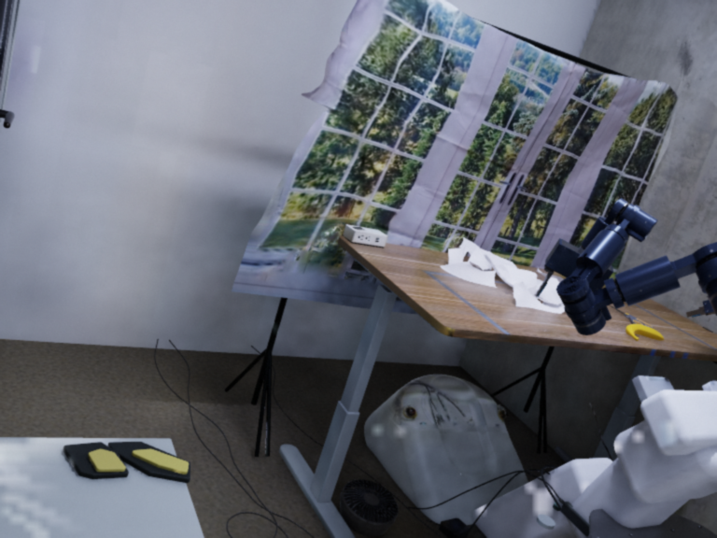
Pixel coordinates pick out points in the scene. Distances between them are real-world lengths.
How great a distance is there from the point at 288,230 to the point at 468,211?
711 millimetres

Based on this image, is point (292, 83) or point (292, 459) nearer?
point (292, 459)

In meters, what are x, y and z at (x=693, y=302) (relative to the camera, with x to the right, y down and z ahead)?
(1.374, 0.136, 2.925)

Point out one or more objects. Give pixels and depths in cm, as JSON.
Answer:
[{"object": "small white box", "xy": [352, 232], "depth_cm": 245.3}, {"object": "yellow toy banana", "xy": [637, 330], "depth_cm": 241.2}, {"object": "crumpled white paper", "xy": [552, 303], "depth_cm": 242.8}, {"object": "floor fan", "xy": [362, 508], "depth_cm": 238.7}]

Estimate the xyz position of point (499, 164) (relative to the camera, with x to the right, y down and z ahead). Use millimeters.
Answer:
(522, -387, 2649)

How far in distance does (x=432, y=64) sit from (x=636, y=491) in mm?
1440

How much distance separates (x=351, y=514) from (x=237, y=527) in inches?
14.94

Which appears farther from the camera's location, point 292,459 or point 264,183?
point 264,183

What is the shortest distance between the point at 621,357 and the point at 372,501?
4.637ft

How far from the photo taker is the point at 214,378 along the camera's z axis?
10.161 ft

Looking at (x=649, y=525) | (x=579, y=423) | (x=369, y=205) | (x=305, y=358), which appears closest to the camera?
(x=649, y=525)

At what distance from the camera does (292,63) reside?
3068 millimetres

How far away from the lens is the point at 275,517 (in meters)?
2.334

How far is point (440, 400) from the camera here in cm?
293.9

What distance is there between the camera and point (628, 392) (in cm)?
307.2

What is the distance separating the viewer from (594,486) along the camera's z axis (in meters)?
2.211

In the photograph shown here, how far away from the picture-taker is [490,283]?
2476 millimetres

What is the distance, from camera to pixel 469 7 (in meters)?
3.329
